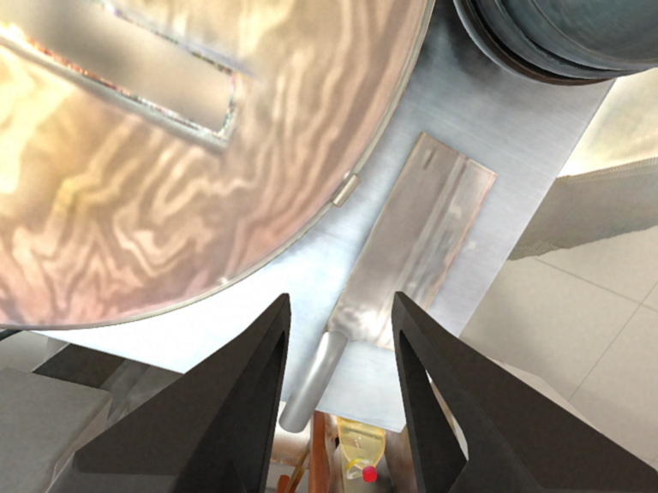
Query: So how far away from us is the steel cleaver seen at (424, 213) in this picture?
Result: It's 25.7 centimeters away.
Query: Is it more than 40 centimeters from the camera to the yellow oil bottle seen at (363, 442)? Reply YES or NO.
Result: YES.
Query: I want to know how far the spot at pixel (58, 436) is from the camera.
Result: Maybe 37.3 centimeters.
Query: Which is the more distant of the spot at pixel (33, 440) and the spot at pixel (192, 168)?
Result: It's the spot at pixel (33, 440).
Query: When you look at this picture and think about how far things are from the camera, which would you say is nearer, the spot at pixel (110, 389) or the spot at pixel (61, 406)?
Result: Pretty sure it's the spot at pixel (61, 406).
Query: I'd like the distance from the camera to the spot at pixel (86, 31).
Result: That's 14.1 centimeters.
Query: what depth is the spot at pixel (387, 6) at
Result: 14.9 centimeters.
